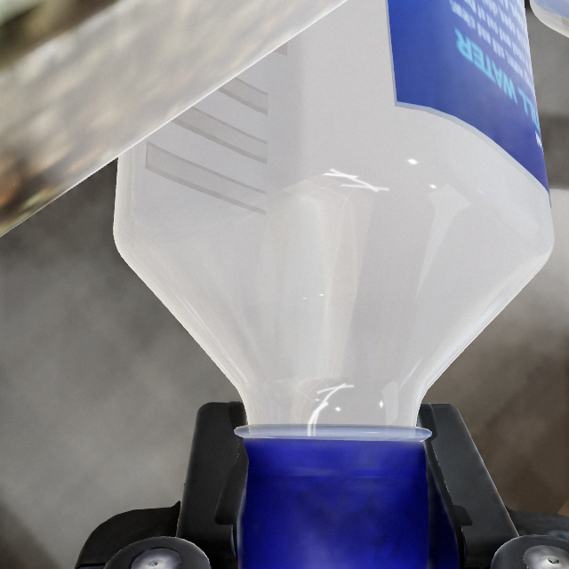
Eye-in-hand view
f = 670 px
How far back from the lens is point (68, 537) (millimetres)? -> The depth is 141 mm.
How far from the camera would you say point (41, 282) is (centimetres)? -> The depth is 15.0 cm.
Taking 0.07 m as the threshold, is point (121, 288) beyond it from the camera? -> Yes.
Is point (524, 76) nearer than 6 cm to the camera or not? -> No.
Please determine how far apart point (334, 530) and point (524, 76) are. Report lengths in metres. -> Approximately 0.075 m.
